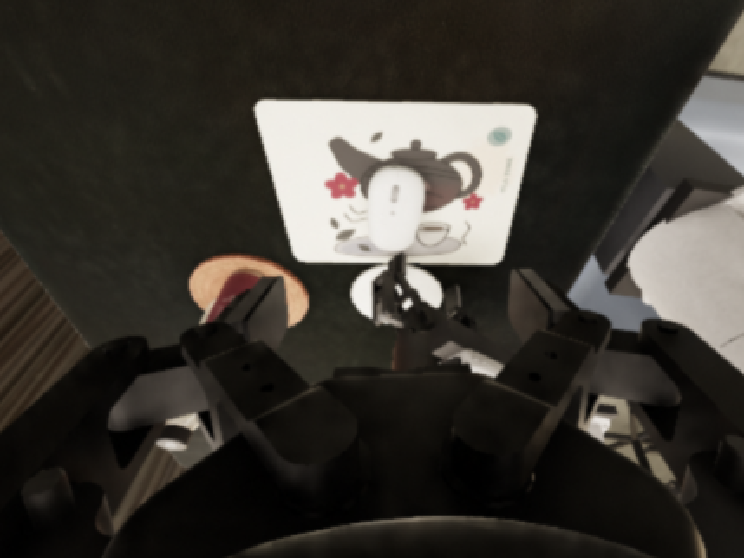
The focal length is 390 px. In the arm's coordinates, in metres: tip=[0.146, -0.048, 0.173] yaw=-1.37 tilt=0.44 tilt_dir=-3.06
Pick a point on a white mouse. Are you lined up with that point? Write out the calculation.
White mouse: pixel (394, 224)
Where the gripper would land: (409, 72)
Gap right in the image ≈ -0.014 m
Gap up in the image ≈ -0.144 m
Image right, in the arm's axes = (cos(yaw), sin(yaw)) = (cos(-1.37), sin(-1.37)) = (0.199, -0.980)
Image up, in the arm's axes = (-sin(yaw), cos(yaw)) = (0.980, 0.199)
Move = gap right × image right + gap up × image up = -0.014 × (0.199, -0.980) + (-0.144) × (0.980, 0.199) = (-0.144, -0.015) m
Goal = tip + move = (0.146, -0.048) + (-0.144, -0.015) = (0.002, -0.063) m
Distance to move = √((-0.144)² + (-0.015)²) = 0.145 m
Lined up (within 0.02 m)? 0.145 ≥ 0.02, so no
